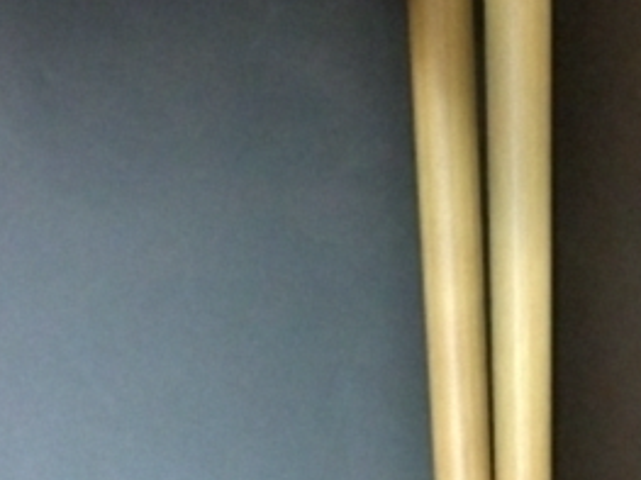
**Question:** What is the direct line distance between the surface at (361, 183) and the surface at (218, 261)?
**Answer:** 1.9cm

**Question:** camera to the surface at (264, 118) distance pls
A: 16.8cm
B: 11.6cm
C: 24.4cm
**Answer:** A: 16.8cm

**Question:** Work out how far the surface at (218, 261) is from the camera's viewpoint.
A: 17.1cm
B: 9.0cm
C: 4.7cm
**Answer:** A: 17.1cm

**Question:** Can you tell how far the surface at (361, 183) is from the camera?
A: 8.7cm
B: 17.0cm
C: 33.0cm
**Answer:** B: 17.0cm

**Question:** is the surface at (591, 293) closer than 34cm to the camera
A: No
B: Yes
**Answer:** B: Yes

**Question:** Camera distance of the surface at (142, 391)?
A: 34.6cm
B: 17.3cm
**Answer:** B: 17.3cm

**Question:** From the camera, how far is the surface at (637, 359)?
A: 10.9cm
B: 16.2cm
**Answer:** B: 16.2cm

